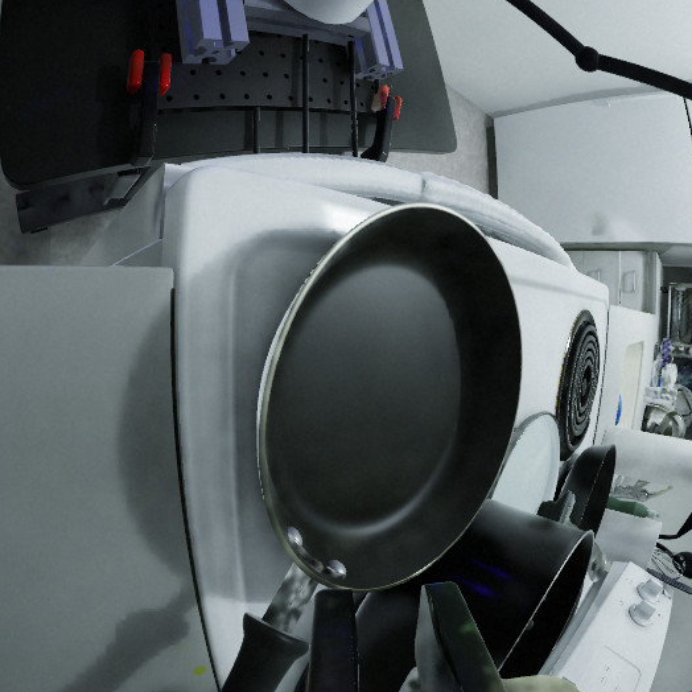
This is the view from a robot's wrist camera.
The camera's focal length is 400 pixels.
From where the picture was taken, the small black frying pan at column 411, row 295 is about 22.7 cm away.
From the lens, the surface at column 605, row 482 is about 63.2 cm away.
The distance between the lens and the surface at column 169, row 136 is 28.5 cm.
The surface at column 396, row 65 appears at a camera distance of 37.6 cm.
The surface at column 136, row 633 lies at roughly 14.1 cm from the camera.
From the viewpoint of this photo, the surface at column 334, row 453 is 20.0 cm away.
